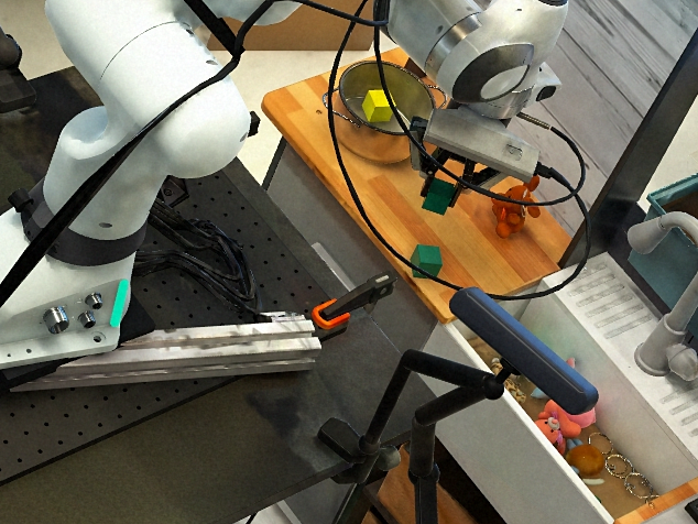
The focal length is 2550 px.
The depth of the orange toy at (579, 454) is 3.10 metres.
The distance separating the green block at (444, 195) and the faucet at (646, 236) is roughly 0.25 metres.
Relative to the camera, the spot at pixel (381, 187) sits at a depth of 3.19 metres.
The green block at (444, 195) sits 3.08 metres from the camera.
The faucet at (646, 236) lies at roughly 3.05 metres from the camera.
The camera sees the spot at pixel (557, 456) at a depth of 3.01 metres.
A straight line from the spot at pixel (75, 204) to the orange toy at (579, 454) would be 0.93 metres long.
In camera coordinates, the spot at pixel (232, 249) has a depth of 2.82 metres.
